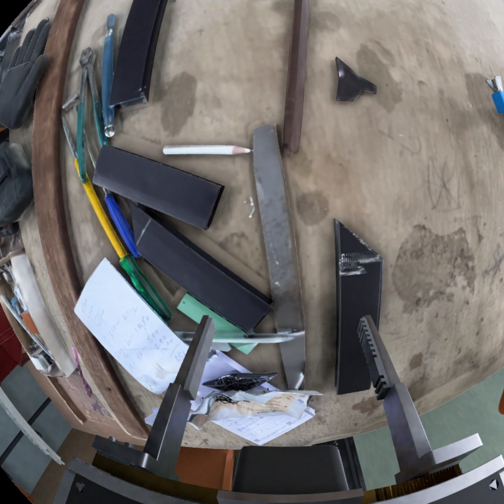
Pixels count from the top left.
Prompt: Need the vertical delta between the gripper's pointing axis and the flat grey metal strip @ <281, 214> in tool coordinates. Measure in inches.
Response: 1.8 inches up

Prompt: Along the approach direction, how far must the gripper still advance to reach the long wooden batten @ <52, 247> (inches)?
Response: 2.5 inches

Prompt: How far should the hand move laterally to line up with the flat grey metal strip @ <281, 214> (inches)?
Response: 0.2 inches to the left

Prompt: lateral offset of the long wooden batten @ <52, 247> from the gripper fingers (inches)?
Response: 10.6 inches to the left

Prompt: sideways move needed to align with the white notepad @ <123, 333> (inches)?
Response: 6.8 inches to the left

